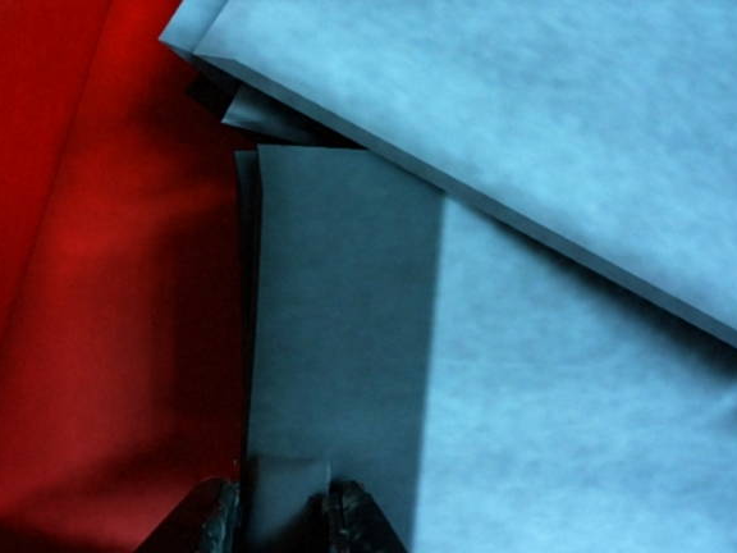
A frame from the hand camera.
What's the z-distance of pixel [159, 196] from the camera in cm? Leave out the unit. 14.5
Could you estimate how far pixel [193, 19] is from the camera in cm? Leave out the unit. 10.0
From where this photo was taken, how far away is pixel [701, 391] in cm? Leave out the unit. 10.3
